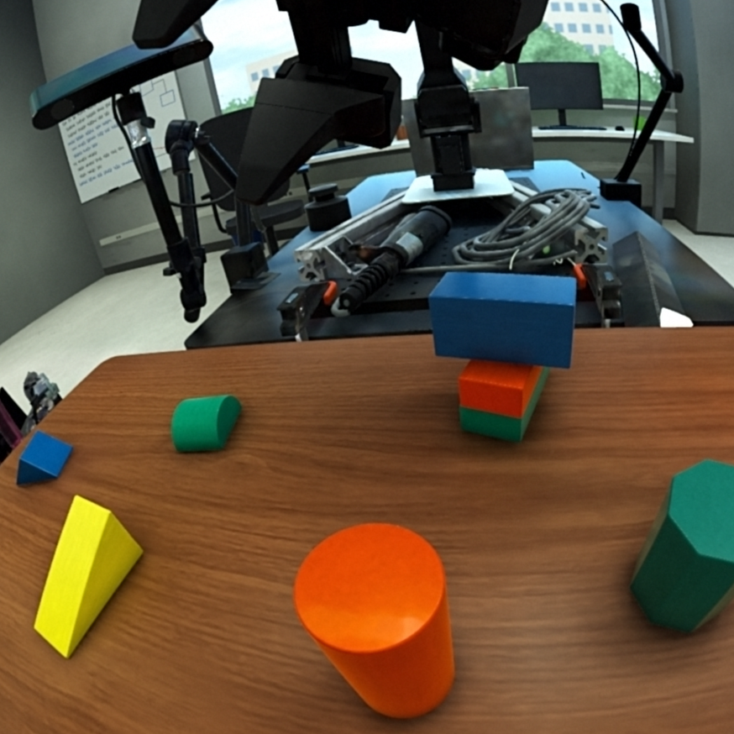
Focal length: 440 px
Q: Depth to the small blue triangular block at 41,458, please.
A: 21.3 centimeters.
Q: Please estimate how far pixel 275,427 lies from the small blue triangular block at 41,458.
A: 15.6 centimeters.
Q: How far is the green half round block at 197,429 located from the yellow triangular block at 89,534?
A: 8.1 centimeters.
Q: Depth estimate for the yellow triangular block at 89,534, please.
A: 14.1 centimeters.
